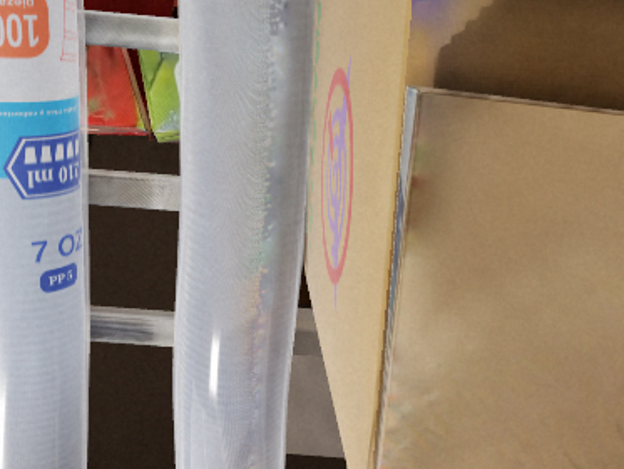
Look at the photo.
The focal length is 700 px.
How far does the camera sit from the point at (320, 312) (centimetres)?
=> 31.9 centimetres.
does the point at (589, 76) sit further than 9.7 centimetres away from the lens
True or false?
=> True.
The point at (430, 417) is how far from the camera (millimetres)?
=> That's 182 millimetres.
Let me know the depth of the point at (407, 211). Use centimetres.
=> Looks like 16.0 centimetres.
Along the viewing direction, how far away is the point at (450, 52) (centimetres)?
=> 16.6 centimetres from the camera.
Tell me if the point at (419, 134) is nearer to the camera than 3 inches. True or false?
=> False.
